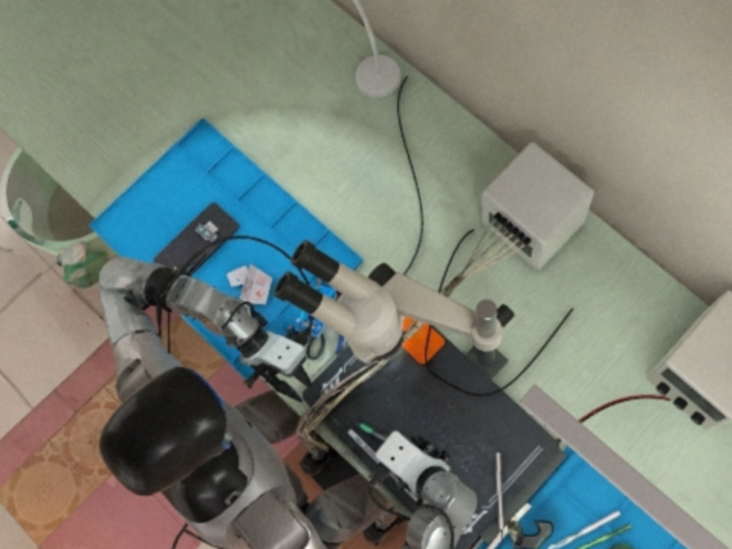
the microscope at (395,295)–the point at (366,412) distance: 0.26 m
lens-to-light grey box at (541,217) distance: 1.22 m
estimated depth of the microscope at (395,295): 1.14 m
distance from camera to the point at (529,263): 1.35 m
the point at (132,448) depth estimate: 0.83 m
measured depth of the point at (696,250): 1.20 m
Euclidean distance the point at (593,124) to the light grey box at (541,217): 0.17 m
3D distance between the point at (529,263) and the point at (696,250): 0.29 m
